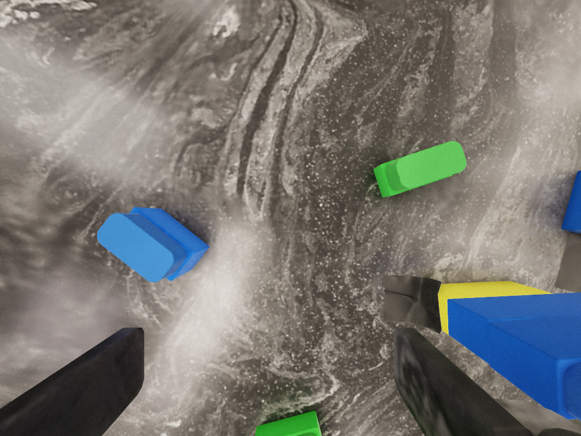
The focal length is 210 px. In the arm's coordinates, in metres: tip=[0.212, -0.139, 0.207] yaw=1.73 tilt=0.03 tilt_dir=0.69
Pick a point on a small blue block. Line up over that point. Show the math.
Small blue block: at (139, 237)
Spot straight below the gripper: (281, 264)
Gap right in the picture ≈ -0.104 m
Gap up in the picture ≈ 0.034 m
Picture right, in the arm's axes = (cos(yaw), sin(yaw)) = (cos(1.73), sin(1.73)) = (-0.159, 0.987)
Picture up, in the arm's axes = (-sin(yaw), cos(yaw)) = (-0.987, -0.159)
Move = gap right · picture right + gap up · picture up = -0.104 · (-0.159, 0.987) + 0.034 · (-0.987, -0.159) = (-0.017, -0.108) m
New position = tip + move = (0.212, -0.139) + (-0.017, -0.108) = (0.195, -0.247) m
Length of the move = √((-0.017)² + (-0.108)²) = 0.109 m
Lined up before the move (within 0.02 m)? 0.109 ≥ 0.02, so no
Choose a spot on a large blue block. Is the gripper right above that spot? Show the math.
Large blue block: at (472, 318)
Spot straight below the gripper: (281, 264)
Gap right in the picture ≈ 0.143 m
Gap up in the picture ≈ -0.026 m
Picture right, in the arm's axes = (cos(yaw), sin(yaw)) = (cos(1.73), sin(1.73)) = (-0.159, 0.987)
Picture up, in the arm's axes = (-sin(yaw), cos(yaw)) = (-0.987, -0.159)
Move = gap right · picture right + gap up · picture up = 0.143 · (-0.159, 0.987) + (-0.026) · (-0.987, -0.159) = (0.003, 0.145) m
New position = tip + move = (0.212, -0.139) + (0.003, 0.145) = (0.215, 0.006) m
Length of the move = √(0.003² + 0.145²) = 0.145 m
Lined up (within 0.02 m)? 0.145 ≥ 0.02, so no
